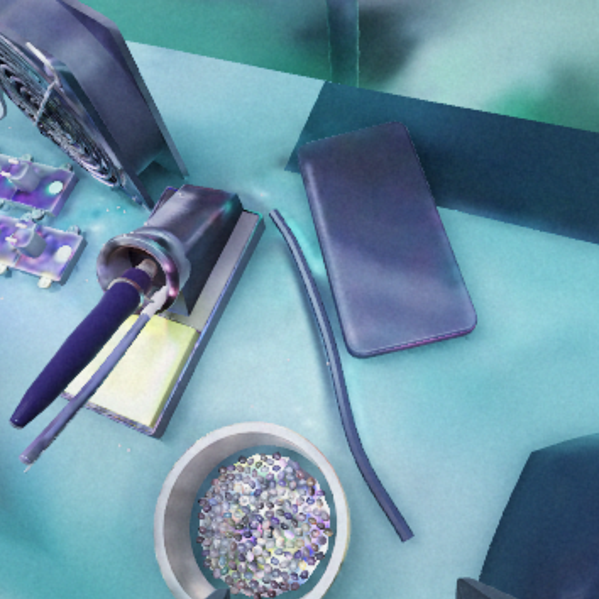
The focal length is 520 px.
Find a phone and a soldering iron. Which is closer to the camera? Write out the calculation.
Phone: at (362, 188), depth ≈ 33.1 cm
Soldering iron: at (51, 379), depth ≈ 20.2 cm
Compare the depths: 20.2 < 33.1
Closer: soldering iron
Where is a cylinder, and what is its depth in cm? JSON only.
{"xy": [171, 535], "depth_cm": 24.9}
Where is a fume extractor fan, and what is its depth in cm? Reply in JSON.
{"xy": [68, 46], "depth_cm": 26.8}
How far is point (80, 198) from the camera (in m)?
0.37
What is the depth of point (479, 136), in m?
0.35
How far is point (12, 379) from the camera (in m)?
0.32
